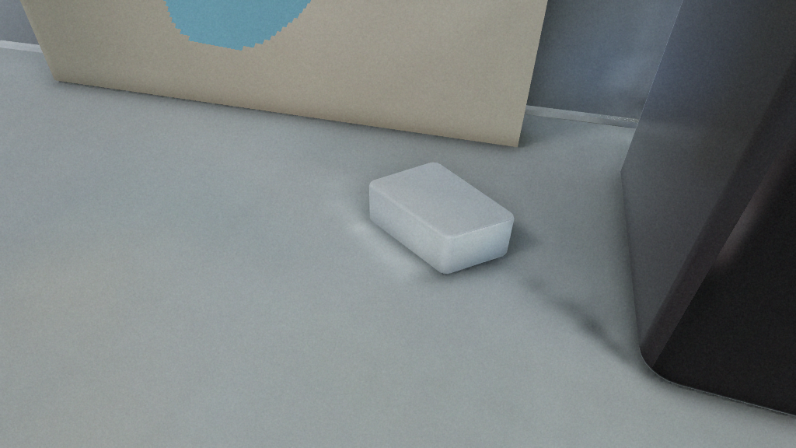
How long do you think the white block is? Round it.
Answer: Around 4 centimetres long.
